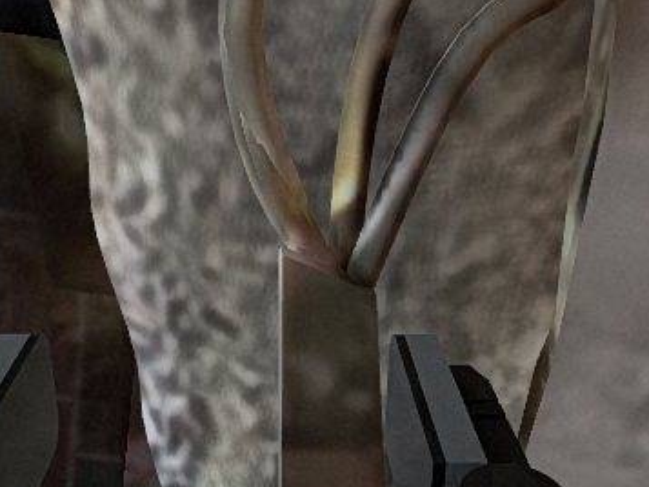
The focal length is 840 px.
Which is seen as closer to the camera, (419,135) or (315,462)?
(419,135)

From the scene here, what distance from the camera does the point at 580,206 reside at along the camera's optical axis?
0.676 ft

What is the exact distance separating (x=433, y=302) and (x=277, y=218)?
0.179ft

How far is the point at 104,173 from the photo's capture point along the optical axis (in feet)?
0.687

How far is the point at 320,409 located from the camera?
0.202 meters

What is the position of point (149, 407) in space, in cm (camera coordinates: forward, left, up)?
(23.4, 5.0, -4.7)

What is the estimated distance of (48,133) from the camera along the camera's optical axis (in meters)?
0.938

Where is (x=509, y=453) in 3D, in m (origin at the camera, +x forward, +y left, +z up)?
(0.110, -0.024, -0.028)

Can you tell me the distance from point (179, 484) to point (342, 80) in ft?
0.409

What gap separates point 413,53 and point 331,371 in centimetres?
7.7

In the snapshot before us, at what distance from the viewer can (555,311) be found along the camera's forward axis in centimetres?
21.8

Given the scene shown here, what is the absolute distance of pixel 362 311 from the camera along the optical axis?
19.2 cm

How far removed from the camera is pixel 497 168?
21.1 centimetres

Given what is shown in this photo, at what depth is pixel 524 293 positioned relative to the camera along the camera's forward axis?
21.7 centimetres

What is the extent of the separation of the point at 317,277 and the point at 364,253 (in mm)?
12
